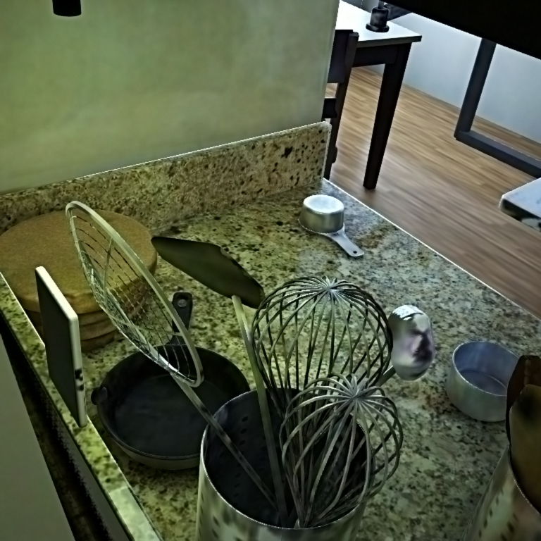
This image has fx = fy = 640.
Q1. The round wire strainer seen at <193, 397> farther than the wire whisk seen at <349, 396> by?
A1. 9.4 cm

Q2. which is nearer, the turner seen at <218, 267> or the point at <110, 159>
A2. the turner seen at <218, 267>

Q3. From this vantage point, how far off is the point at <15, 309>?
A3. 62.3 cm

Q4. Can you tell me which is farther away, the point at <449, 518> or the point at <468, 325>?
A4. the point at <468, 325>

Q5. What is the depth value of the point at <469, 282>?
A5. 92.7 cm

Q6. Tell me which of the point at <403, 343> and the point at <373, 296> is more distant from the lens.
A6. the point at <373, 296>

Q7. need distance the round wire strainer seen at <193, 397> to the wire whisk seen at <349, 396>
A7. 13.1 cm

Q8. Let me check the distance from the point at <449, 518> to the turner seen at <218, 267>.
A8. 35.0 cm

